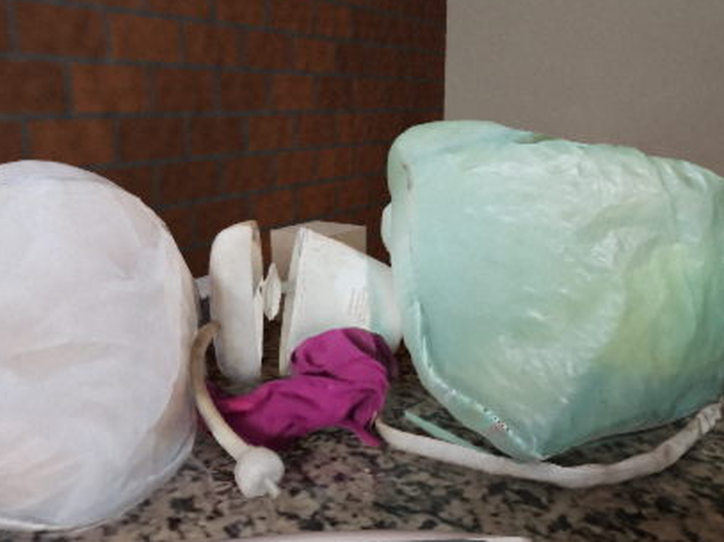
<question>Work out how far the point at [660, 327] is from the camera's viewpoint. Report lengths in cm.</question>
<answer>41.8 cm.</answer>
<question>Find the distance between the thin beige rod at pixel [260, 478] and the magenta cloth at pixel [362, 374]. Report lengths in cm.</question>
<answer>12.9 cm.</answer>
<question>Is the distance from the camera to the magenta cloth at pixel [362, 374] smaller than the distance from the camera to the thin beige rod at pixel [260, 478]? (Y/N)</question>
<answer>N.</answer>
